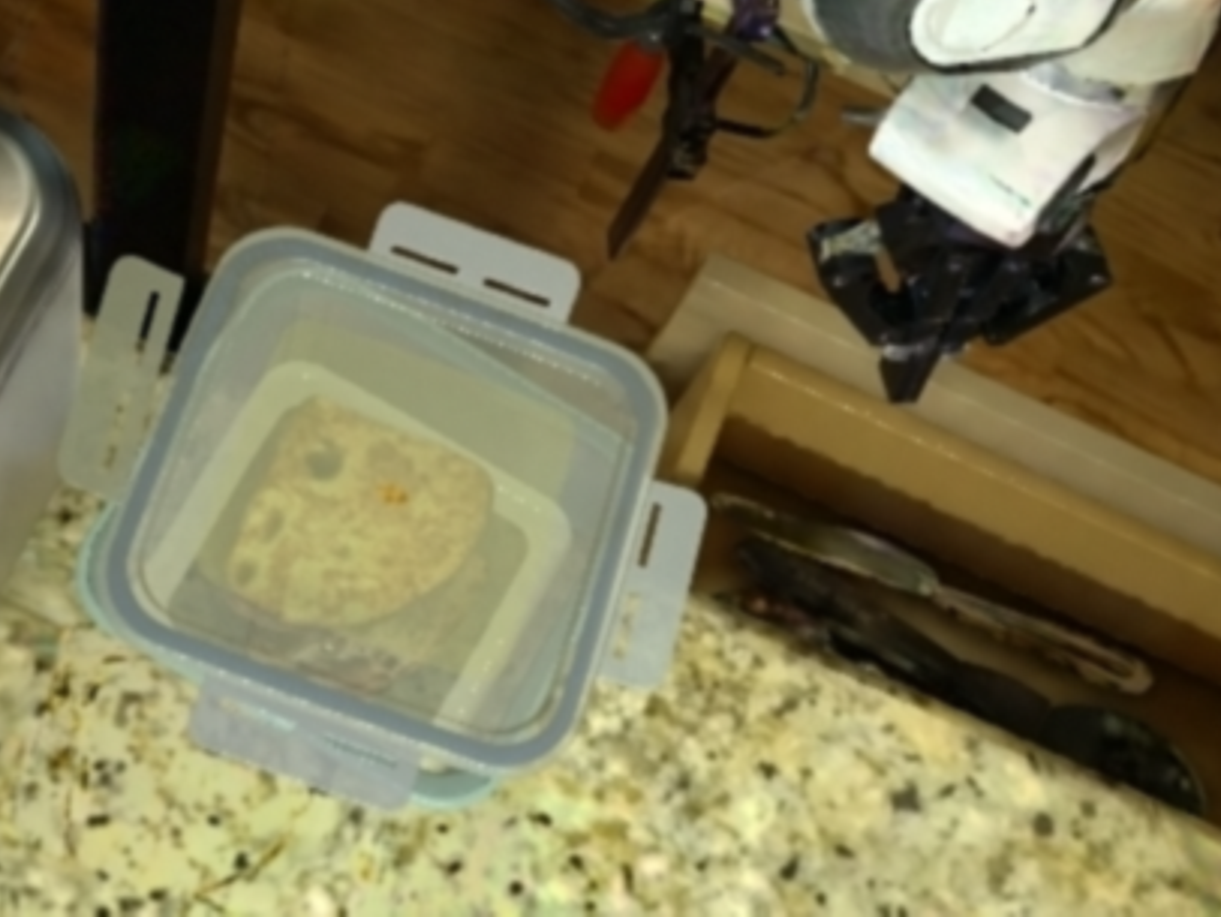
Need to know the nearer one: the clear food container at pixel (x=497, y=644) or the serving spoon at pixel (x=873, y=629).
The clear food container.

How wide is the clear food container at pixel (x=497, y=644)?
21.3 cm.

